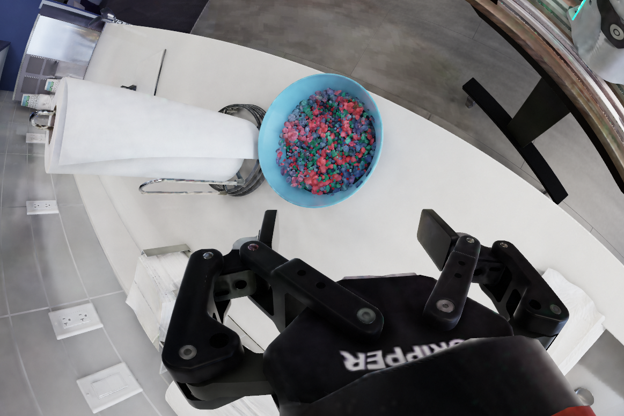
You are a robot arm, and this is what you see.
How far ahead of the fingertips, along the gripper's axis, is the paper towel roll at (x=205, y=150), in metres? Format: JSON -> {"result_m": 0.166}
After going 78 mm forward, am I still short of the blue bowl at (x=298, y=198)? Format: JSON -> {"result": true}
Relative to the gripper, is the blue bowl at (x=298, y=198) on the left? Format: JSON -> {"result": true}
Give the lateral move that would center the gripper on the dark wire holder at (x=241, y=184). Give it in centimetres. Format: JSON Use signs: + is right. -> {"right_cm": -12.0}
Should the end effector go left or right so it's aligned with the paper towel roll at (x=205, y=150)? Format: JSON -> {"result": "left"}
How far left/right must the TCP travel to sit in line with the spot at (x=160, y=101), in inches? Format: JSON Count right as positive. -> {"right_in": -7.4}
